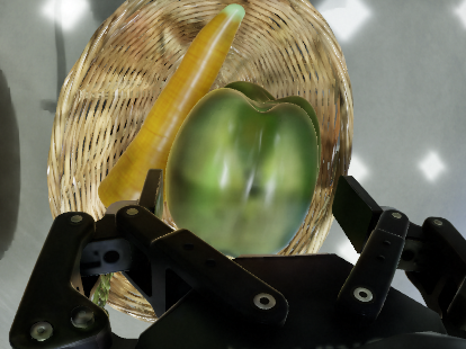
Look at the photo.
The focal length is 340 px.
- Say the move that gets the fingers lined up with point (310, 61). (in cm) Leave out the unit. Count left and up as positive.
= -3.3, +5.9
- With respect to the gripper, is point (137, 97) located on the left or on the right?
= left
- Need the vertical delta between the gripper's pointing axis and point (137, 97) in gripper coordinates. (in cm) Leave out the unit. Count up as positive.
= +3.0
